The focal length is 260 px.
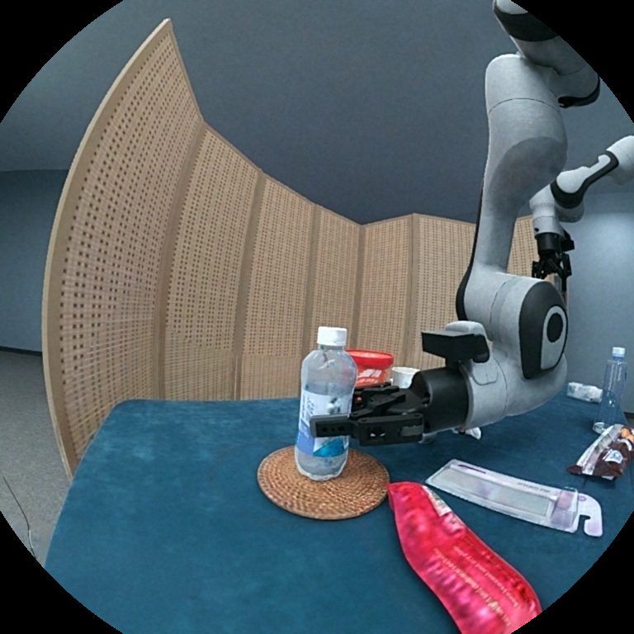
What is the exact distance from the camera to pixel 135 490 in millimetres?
170

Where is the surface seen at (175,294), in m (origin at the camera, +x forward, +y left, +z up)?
(0.792, 0.491, 0.079)

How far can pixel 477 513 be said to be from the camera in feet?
0.567

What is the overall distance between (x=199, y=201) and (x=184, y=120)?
323 millimetres

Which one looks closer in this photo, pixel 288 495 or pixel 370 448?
pixel 288 495

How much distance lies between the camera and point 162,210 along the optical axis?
639 millimetres

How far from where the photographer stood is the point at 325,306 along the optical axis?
168.5 centimetres

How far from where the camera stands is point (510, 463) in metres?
0.256

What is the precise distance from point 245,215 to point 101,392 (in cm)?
98.2

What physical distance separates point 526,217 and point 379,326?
49.72 inches

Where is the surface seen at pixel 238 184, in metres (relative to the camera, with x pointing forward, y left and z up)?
(1.030, 0.362, 0.609)

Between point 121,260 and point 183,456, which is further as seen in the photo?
point 121,260

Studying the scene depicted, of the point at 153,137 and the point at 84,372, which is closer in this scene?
the point at 84,372

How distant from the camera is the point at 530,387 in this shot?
0.216 meters

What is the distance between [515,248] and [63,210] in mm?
1945

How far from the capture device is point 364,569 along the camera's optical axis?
0.126 meters

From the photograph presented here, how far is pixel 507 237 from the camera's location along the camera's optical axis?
0.928 ft
